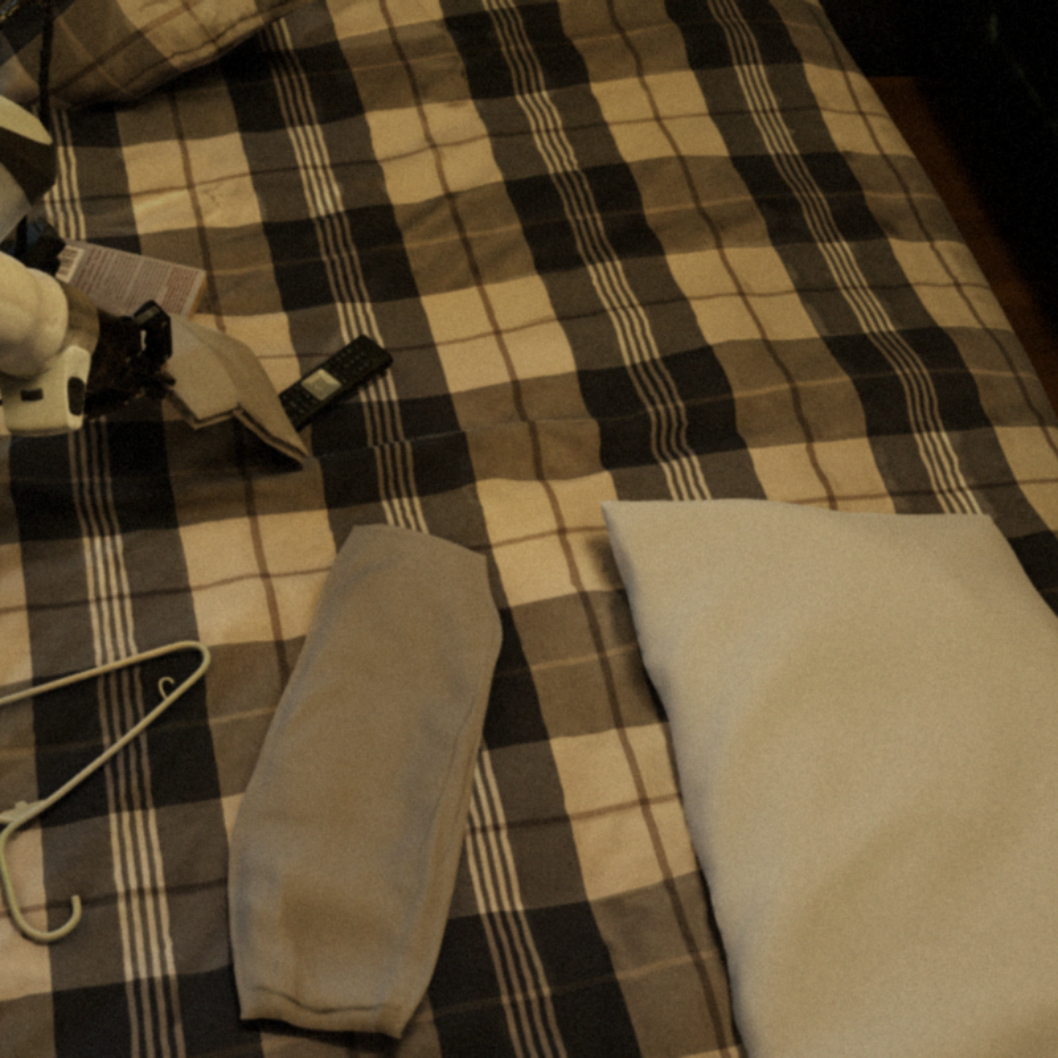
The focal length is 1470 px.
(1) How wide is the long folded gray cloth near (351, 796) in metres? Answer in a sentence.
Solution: The estimated width of the long folded gray cloth near (351, 796) is 0.20 m.
